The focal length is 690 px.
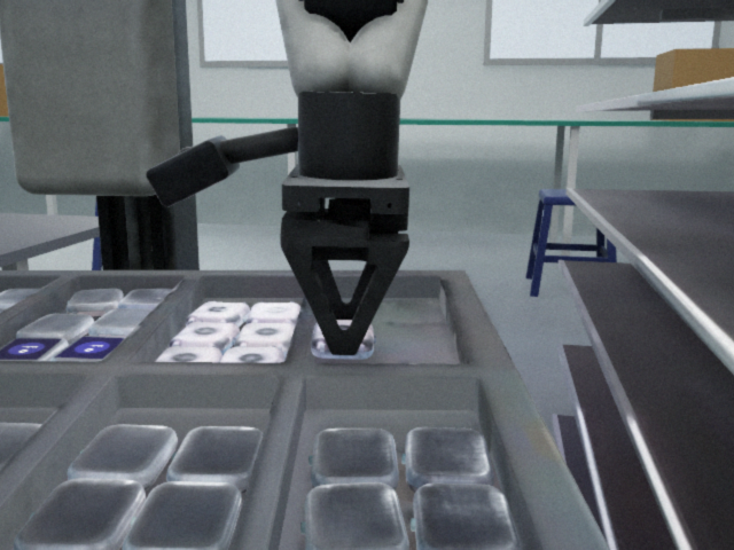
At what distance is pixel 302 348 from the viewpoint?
39.9 cm

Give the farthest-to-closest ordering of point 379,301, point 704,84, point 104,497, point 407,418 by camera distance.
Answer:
1. point 704,84
2. point 379,301
3. point 407,418
4. point 104,497

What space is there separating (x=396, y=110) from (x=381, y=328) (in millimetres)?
173

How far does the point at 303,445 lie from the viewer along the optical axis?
33.0 cm

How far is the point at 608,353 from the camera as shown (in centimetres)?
87.1

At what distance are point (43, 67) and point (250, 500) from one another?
2.072ft

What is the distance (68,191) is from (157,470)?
0.553 meters

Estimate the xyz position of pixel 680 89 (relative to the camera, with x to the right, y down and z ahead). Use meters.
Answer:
(0.259, -0.153, 0.574)

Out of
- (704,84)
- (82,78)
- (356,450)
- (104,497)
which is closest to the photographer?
(104,497)

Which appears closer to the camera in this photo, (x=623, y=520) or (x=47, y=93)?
(x=47, y=93)

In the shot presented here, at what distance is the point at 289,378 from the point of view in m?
0.358

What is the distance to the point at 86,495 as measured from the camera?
10.56 inches

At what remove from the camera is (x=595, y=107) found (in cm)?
106.2

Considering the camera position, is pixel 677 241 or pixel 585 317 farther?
pixel 585 317

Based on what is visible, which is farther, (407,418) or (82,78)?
(82,78)

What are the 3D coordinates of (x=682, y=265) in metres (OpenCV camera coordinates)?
(0.301, -0.009, 0.663)

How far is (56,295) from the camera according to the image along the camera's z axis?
0.517 metres

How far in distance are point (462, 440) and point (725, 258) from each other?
19.85 inches

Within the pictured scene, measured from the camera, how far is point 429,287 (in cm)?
55.8

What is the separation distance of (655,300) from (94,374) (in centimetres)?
96.0

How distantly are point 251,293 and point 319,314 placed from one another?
187 mm

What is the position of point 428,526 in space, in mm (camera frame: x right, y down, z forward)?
(22, 92, 252)

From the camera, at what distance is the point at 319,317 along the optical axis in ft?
1.267
